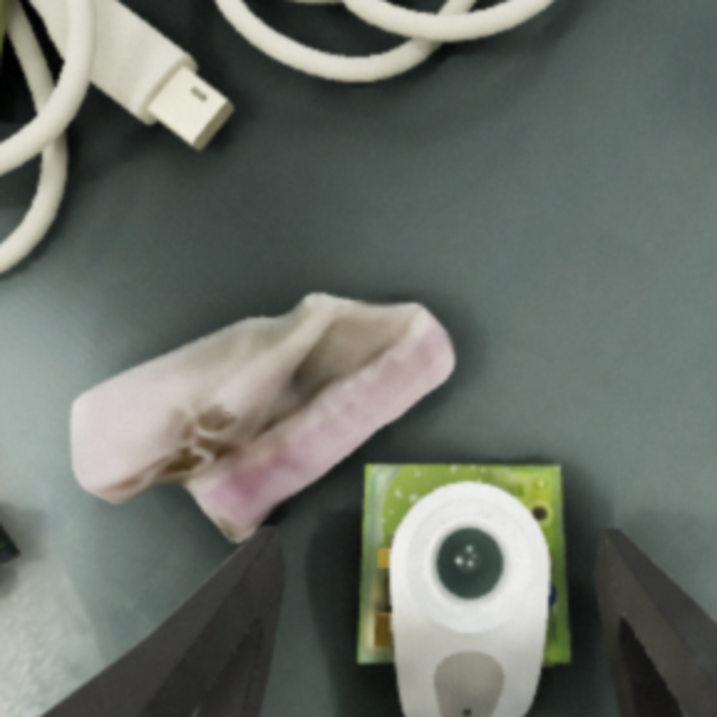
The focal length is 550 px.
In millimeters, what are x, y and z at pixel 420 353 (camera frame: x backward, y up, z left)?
(-107, 2, -15)

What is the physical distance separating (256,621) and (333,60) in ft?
0.354

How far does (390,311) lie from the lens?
10.4 centimetres

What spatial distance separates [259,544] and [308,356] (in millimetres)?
34

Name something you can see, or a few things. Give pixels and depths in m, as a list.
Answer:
- pale pink rag (356, 375): 0.112 m

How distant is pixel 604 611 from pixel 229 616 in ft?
0.218

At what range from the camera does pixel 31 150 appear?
11.7cm

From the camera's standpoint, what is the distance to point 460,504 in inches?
3.80

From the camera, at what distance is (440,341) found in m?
0.108

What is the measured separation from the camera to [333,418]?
0.370 ft

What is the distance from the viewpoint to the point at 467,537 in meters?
0.097

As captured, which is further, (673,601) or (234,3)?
(234,3)

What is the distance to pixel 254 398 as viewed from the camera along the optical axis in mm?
111

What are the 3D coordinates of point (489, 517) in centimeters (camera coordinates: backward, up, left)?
(-9.6, -2.7, -2.5)

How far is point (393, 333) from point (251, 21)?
7.0 cm

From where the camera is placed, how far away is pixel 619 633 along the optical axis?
0.304 ft
